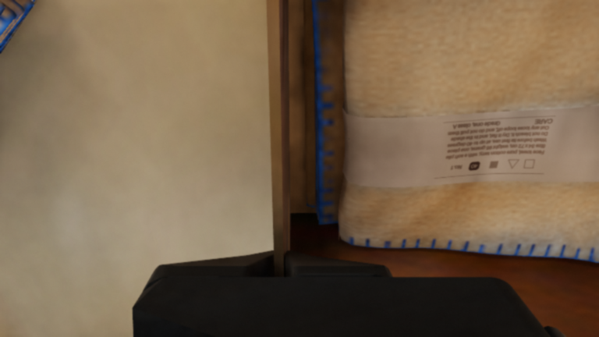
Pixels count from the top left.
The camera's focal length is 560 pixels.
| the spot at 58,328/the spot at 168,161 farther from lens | the spot at 58,328 |
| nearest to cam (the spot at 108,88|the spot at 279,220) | the spot at 279,220 |
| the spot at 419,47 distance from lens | 0.253 m |
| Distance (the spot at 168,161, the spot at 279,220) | 0.231 m |
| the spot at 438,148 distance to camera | 0.282 m |
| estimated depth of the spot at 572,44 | 0.258 m |
